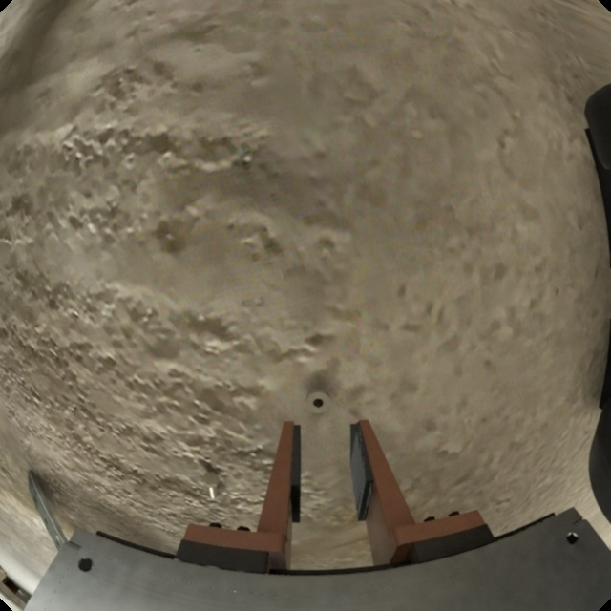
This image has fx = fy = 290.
The camera sees the spot at x=106, y=536 at a depth of 2.0in.
The straight-line distance between the spot at x=601, y=400 and the spot at x=287, y=504 is 12.9in.
The range from the camera to the spot at x=296, y=445 is 4.1in.
From the look of it, the spot at x=601, y=400 is 6.9in from the camera.
The spot at x=287, y=504 sits 2.9in from the camera.
In the real scene, the spot at x=389, y=531 and the spot at x=213, y=580 are separated by 1.9in, point to point.
